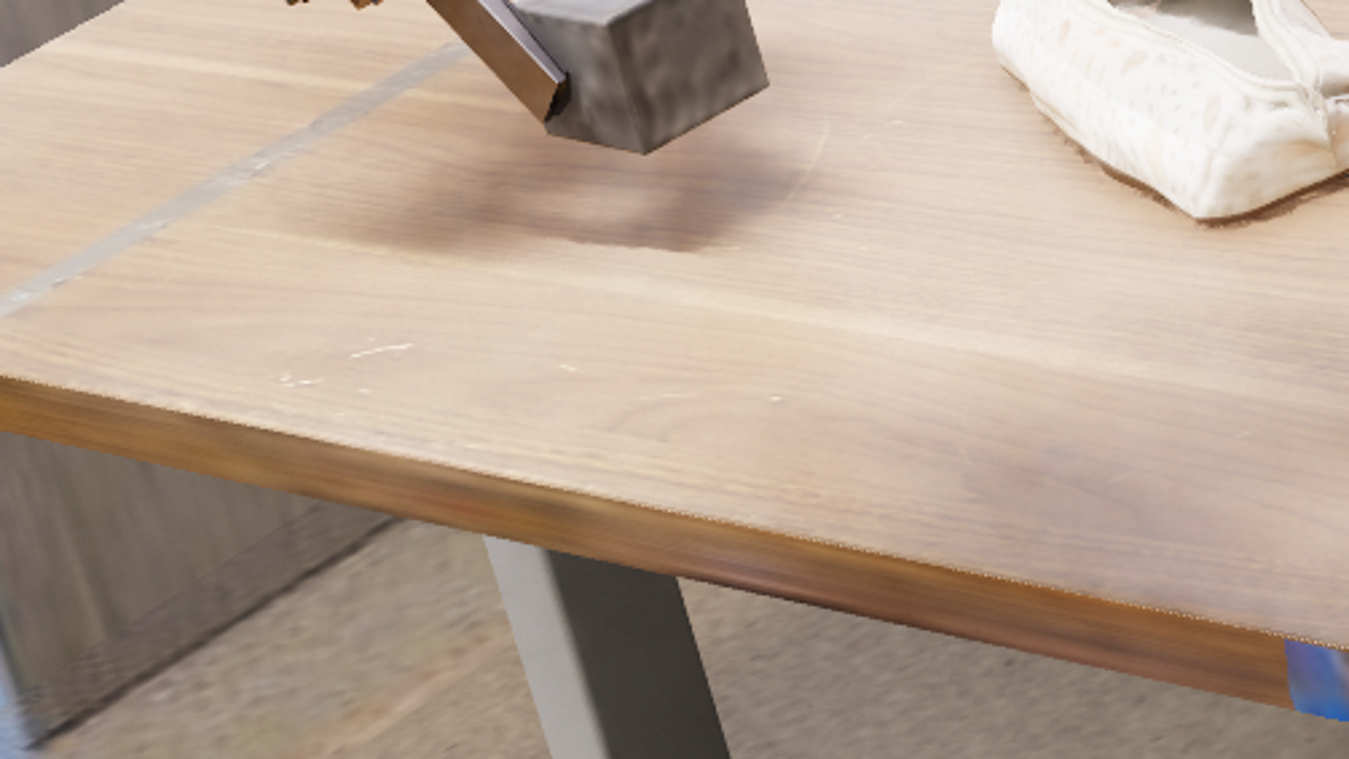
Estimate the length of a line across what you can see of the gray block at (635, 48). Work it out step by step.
Actual span: about 6.2 cm
Edge pixels: (568, 68), (750, 14)
Span in pixels = sqrt((750 - 568)^2 + (68 - 14)^2) = 190 px
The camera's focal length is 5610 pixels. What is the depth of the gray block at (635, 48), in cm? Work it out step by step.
Depth = focal length * actual span / span in pixels = 5610 * 6.2 / 190 = 183.1 cm
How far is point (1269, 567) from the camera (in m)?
1.496
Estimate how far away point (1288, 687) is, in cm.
146.6
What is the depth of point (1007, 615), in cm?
154.2
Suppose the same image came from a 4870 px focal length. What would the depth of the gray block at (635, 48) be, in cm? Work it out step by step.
Depth = focal length * actual span / span in pixels = 4870 * 6.2 / 190 = 158.9 cm
